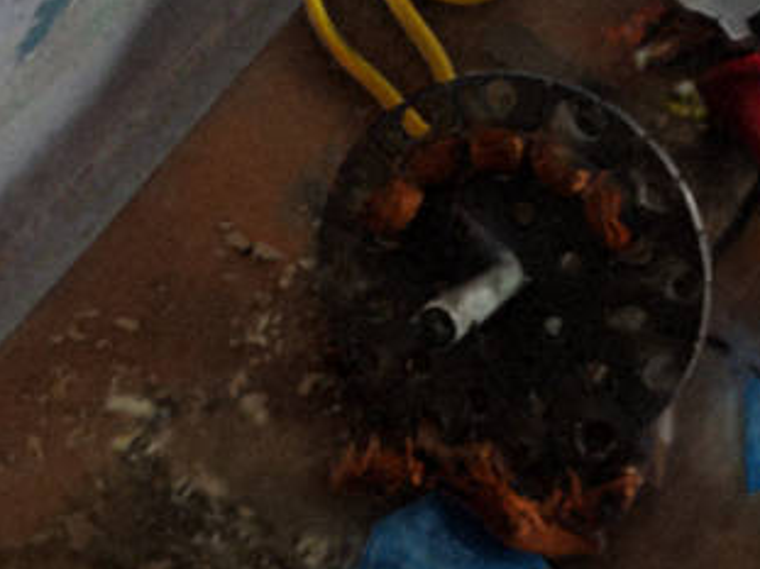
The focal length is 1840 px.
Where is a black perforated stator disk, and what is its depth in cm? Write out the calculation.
Pixel: (482, 191)
Opposite edges: (325, 202), (706, 332)
Size in the image = sqrt((706 - 325)**2 + (332 - 202)**2) = 403 px
Real size ~ 14.2 cm
Depth = focal length * real size / size in the image = 1840 * 14.2 / 403 = 64.8 cm
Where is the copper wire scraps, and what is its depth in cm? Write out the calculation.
Pixel: (372, 455)
Opposite edges: (330, 456), (630, 507)
Size in the image = sqrt((630 - 330)**2 + (507 - 456)**2) = 304 px
Real size ~ 10.7 cm
Depth = focal length * real size / size in the image = 1840 * 10.7 / 304 = 64.8 cm
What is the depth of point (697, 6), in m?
0.72
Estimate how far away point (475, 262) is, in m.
0.64
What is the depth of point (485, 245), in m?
0.64
